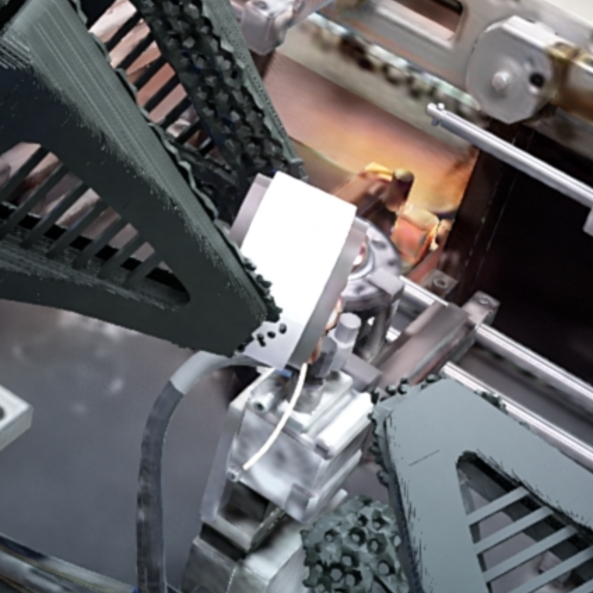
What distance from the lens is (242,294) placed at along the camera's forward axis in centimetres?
28.5

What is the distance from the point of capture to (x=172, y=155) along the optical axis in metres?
0.273

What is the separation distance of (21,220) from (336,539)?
9.7cm

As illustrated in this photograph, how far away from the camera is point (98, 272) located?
0.951 feet

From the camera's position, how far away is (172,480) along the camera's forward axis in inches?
25.41

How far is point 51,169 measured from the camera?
2.115 ft

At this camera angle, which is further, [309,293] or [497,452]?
[309,293]

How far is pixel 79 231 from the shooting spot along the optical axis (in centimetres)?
28.2

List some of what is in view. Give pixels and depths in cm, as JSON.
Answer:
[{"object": "copper wound stator", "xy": [272, 216], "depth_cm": 29.3}]

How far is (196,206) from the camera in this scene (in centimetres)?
27.7

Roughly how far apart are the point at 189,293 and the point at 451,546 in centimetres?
7.0

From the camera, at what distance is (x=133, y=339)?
0.704 m

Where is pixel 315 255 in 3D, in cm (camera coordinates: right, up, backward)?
(0.4, 0.8, -29.2)

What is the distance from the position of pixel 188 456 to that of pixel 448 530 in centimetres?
41.0

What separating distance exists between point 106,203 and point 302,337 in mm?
49

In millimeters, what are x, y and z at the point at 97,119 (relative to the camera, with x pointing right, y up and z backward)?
(-33, 29, -257)
